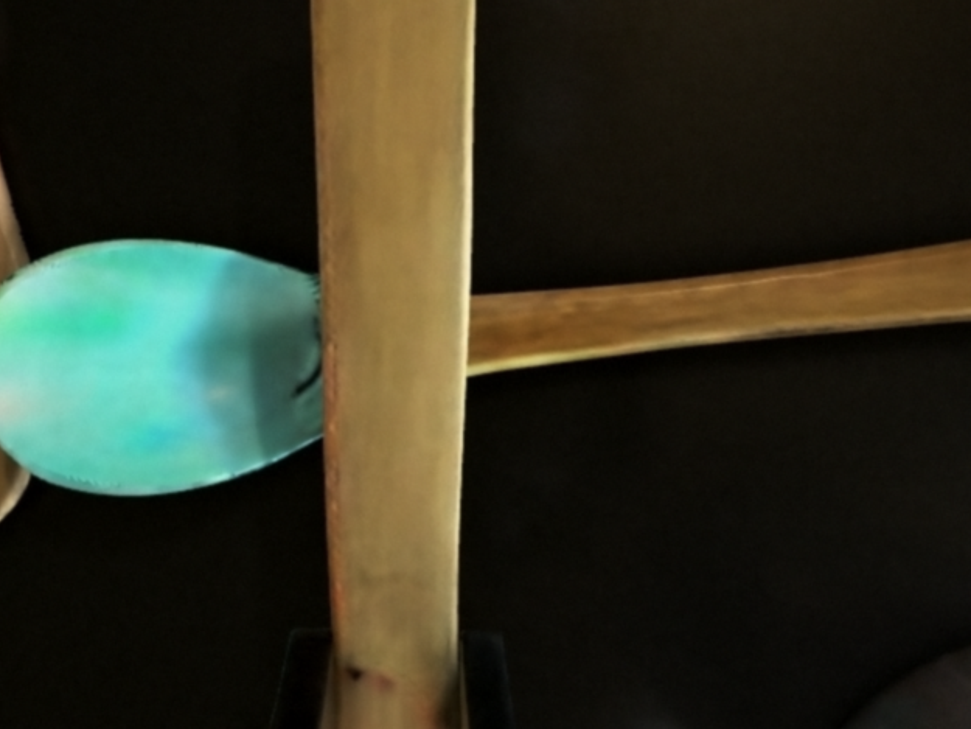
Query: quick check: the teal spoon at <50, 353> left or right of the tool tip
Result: Left.
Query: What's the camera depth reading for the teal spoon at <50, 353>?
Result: 5.8 inches.
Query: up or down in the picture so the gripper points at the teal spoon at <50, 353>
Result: Up.
